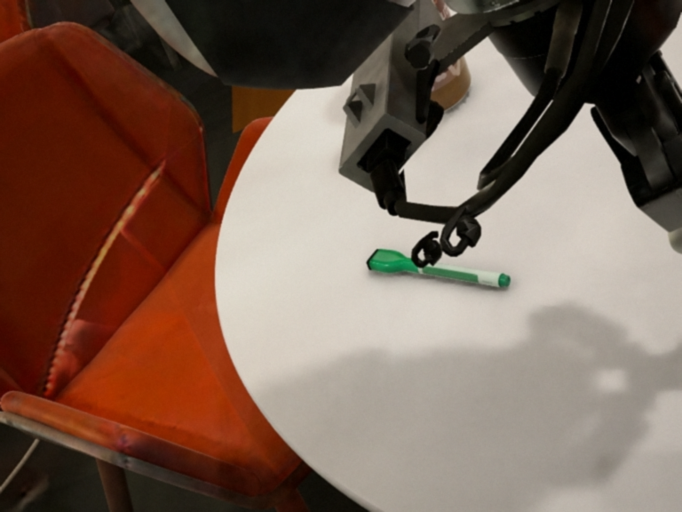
Q: If I'm looking through this camera, how far away is the spot at pixel (208, 469)?
Options: 920 mm | 2424 mm | 1493 mm
A: 920 mm
Q: Distance from camera: which is greater, the spot at pixel (667, 493) or the spot at pixel (331, 60)?
Options: the spot at pixel (331, 60) | the spot at pixel (667, 493)
A: the spot at pixel (667, 493)
Q: Could you work out the distance between the spot at pixel (416, 114) and the spot at pixel (7, 251)?
Options: 1714 mm | 1036 mm | 378 mm | 626 mm
A: 1036 mm
Q: Compute the depth of the spot at pixel (10, 292) in camera coordinates.
Options: 1223 mm | 1958 mm
A: 1223 mm
Q: Quick one: depth of the spot at pixel (7, 251)?
Options: 1747 mm | 2485 mm | 3536 mm | 1228 mm
A: 1228 mm
Q: What's the distance from my viewpoint to the spot at pixel (416, 114)?
Options: 327 mm | 686 mm
A: 327 mm
Q: what is distance of the spot at pixel (390, 381) to the camera
Options: 395 mm | 588 mm | 877 mm | 265 mm
A: 588 mm
Q: how far the spot at pixel (667, 493) from the spot at pixel (208, 469)
Options: 289 mm | 73 mm | 146 mm | 574 mm
A: 574 mm
